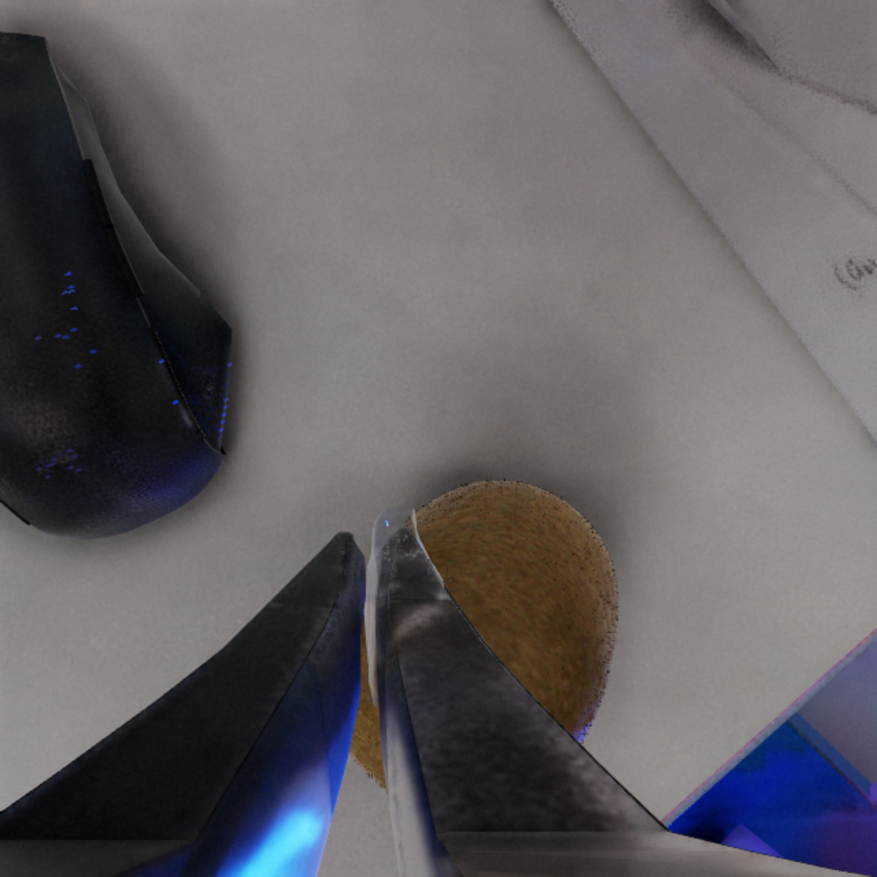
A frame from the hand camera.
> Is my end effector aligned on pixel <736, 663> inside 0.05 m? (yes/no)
No.
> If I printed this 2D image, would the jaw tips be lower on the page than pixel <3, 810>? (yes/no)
No.
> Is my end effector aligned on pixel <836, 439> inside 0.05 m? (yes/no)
No.
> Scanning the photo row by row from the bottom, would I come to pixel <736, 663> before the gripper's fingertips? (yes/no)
Yes.
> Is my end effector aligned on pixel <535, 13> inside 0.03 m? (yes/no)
No.
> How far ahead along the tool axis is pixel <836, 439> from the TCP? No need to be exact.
0.08 m.
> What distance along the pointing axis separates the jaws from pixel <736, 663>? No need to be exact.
0.06 m.
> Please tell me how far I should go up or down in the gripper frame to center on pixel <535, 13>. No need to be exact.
0.07 m up.
